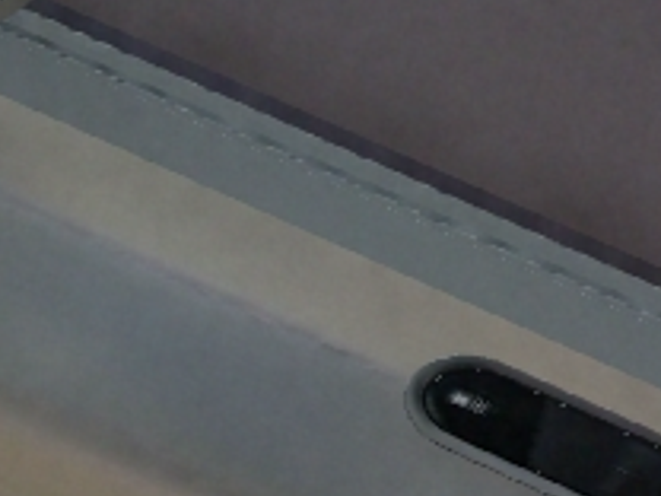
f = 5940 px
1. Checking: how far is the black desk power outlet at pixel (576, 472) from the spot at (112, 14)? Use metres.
around 0.3 metres
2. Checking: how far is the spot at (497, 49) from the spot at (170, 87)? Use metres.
around 0.2 metres
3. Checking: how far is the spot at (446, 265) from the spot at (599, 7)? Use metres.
around 0.2 metres
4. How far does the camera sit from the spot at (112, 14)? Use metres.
around 2.9 metres
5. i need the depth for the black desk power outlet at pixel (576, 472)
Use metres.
around 2.9 metres
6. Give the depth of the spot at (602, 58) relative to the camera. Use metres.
around 2.8 metres
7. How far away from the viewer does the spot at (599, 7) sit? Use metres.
around 2.8 metres
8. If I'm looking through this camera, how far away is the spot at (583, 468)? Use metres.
around 2.9 metres
